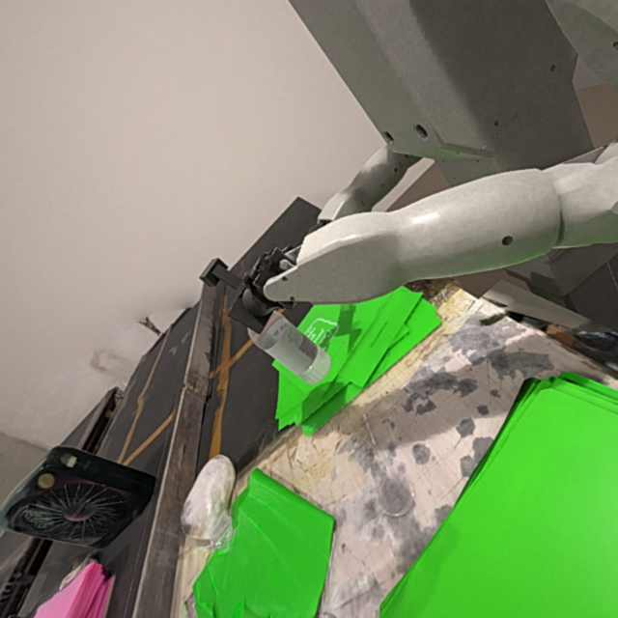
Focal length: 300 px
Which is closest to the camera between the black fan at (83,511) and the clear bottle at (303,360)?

The clear bottle.

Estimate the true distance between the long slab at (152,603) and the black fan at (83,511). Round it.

24 inches.

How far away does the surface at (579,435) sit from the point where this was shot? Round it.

15 inches.

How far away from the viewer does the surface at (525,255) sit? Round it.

13 inches.

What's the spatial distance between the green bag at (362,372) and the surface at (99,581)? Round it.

45 inches.

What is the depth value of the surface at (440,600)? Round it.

15 inches.

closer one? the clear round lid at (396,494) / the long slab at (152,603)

The clear round lid.

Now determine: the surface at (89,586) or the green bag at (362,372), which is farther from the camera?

The surface at (89,586).

